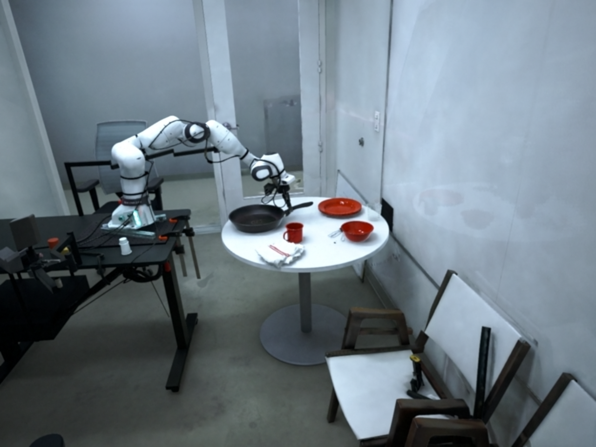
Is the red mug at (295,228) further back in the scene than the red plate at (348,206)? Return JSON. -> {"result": false}
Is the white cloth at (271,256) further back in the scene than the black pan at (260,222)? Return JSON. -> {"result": false}
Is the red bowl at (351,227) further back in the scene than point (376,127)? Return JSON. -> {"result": false}
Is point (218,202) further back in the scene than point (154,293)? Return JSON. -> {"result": true}
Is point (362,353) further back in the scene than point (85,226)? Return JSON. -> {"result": false}
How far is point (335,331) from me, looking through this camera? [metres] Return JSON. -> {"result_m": 2.46}
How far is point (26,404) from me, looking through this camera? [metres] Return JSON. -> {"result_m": 2.06}
